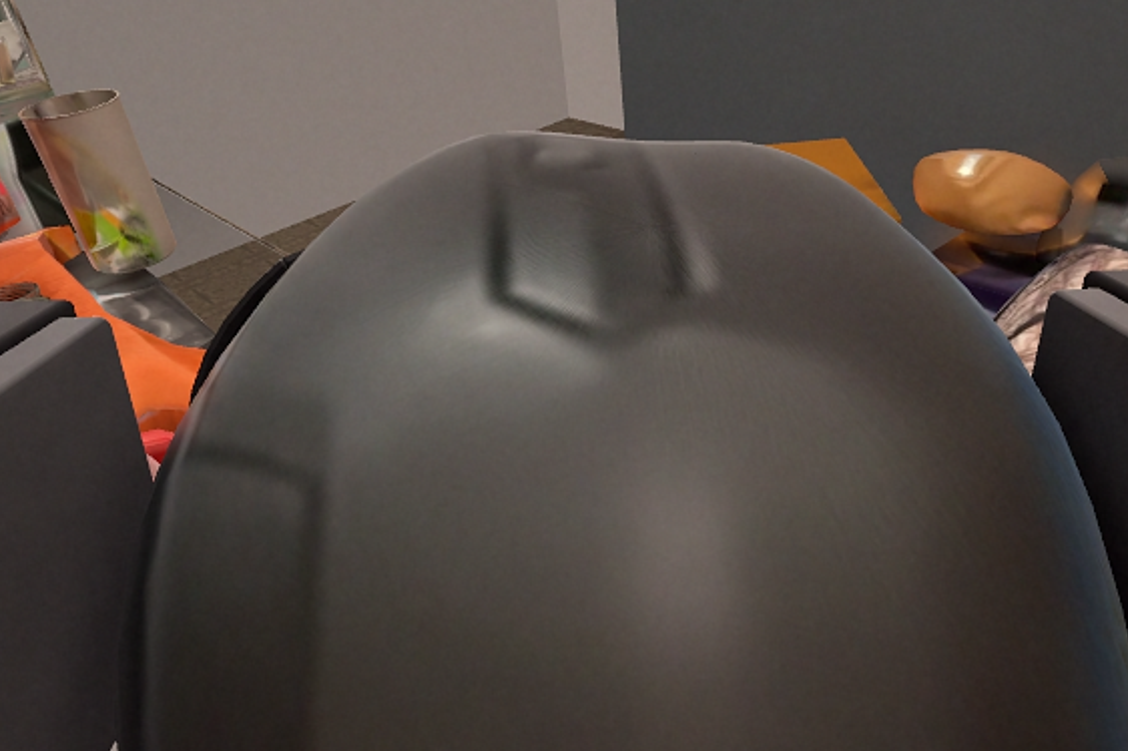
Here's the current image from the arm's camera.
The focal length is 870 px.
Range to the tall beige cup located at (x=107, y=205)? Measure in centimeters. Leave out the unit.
70.4
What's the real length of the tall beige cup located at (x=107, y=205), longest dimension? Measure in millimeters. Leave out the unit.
152
